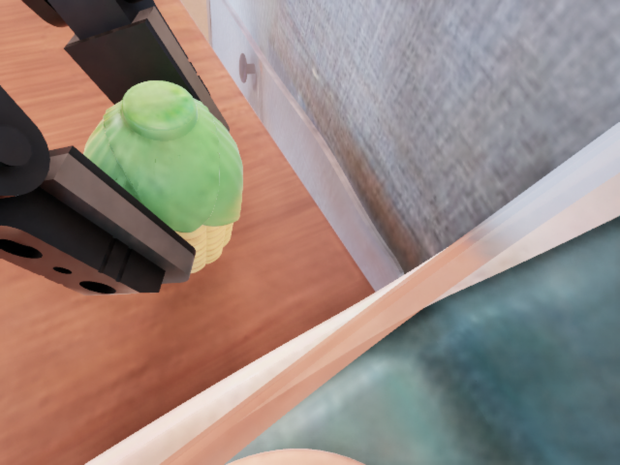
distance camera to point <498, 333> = 8.4 centimetres.
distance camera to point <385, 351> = 10.1 centimetres.
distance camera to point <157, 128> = 6.4 centimetres.
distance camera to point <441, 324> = 10.0 centimetres.
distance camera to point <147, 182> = 6.8 centimetres.
